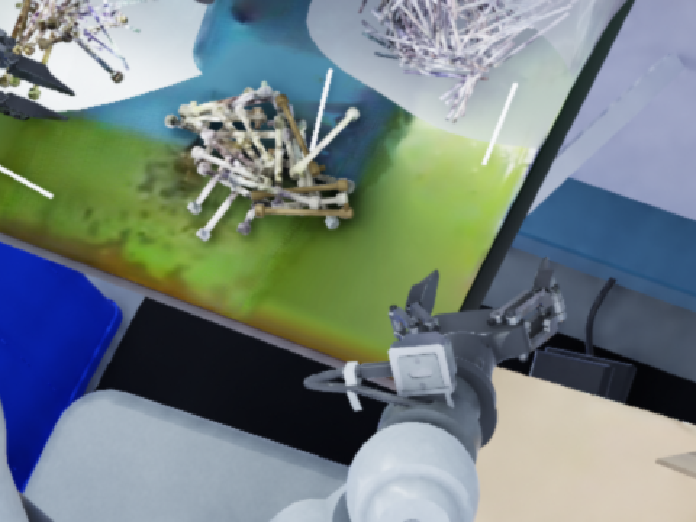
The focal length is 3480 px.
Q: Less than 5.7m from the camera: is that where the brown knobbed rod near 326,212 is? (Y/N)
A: Y
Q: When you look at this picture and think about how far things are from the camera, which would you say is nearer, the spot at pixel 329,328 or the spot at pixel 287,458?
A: the spot at pixel 329,328
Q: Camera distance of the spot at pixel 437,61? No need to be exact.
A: roughly 3.0m
